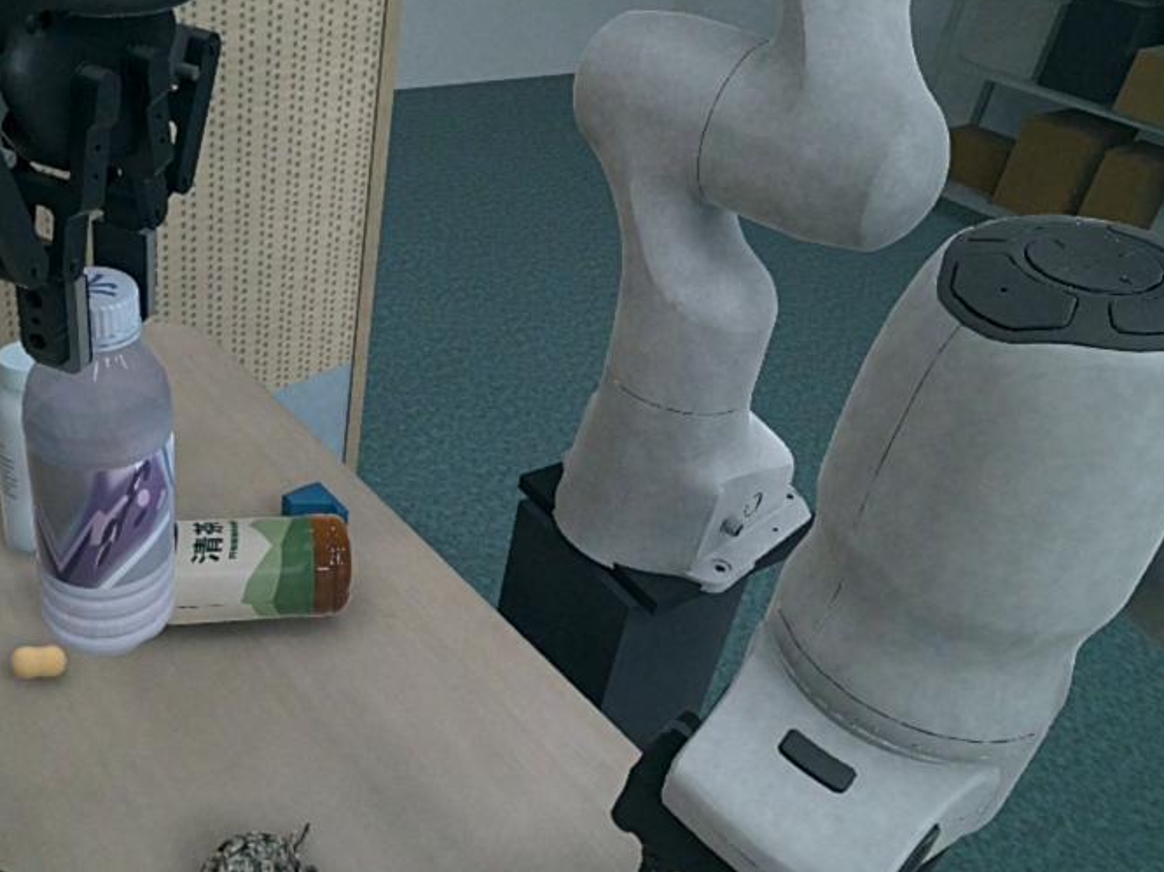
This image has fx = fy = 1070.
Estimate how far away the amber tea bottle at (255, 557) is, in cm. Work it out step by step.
Physical size ≈ 6.5 cm
Edge pixels: (254, 519), (259, 618)
Size in the image = √((259 − 254)² + (618 − 519)²) = 99 px
Depth = focal length × physical size ÷ size in the image = 1070 × 6.5 ÷ 99 = 70.3 cm
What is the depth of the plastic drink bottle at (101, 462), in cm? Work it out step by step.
Physical size ≈ 5.3 cm
Edge pixels: (26, 462), (173, 462)
Size in the image = 173 − 26 = 147 px
Depth = focal length × physical size ÷ size in the image = 1070 × 5.3 ÷ 147 = 38.6 cm
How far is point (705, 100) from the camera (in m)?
0.660
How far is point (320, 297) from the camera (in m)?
1.716
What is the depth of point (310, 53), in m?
1.476
